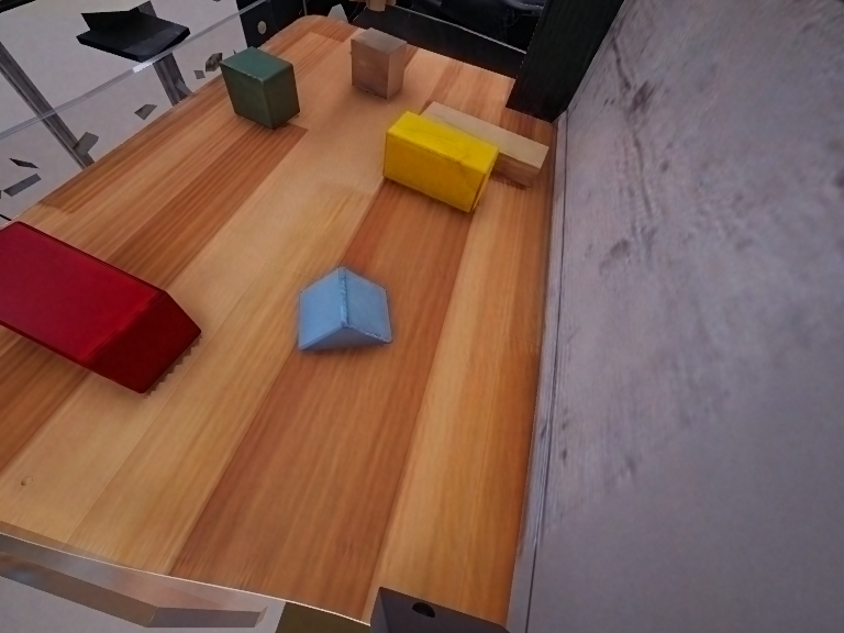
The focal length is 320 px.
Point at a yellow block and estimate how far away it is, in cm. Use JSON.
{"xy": [448, 162], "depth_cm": 17.1}
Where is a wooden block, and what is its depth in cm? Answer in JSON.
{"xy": [385, 71], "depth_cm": 22.7}
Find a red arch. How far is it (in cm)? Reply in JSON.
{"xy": [98, 318], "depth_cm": 9.6}
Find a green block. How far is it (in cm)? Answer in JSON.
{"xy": [268, 98], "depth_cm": 18.5}
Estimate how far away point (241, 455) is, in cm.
11.1
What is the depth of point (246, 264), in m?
0.15
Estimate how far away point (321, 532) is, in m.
0.10
